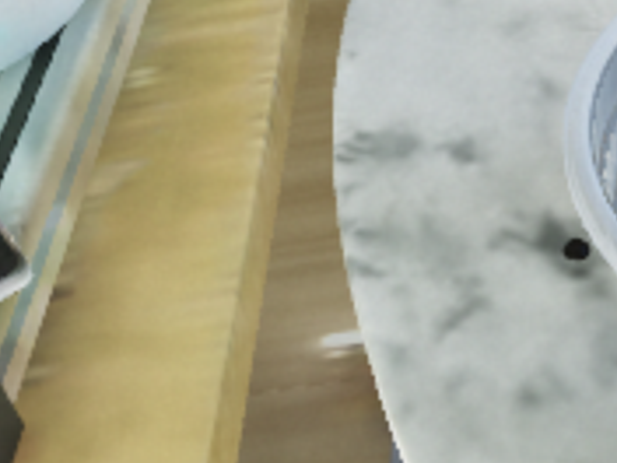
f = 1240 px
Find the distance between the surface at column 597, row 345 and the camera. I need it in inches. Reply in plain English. The depth of the surface at column 597, row 345 is 13.4 inches.
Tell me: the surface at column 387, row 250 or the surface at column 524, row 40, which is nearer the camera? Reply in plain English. From the camera's viewpoint, the closer of the surface at column 387, row 250 and the surface at column 524, row 40 is the surface at column 387, row 250.
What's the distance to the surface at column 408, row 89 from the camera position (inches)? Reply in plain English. Seen from the camera, the surface at column 408, row 89 lies at a depth of 17.3 inches.
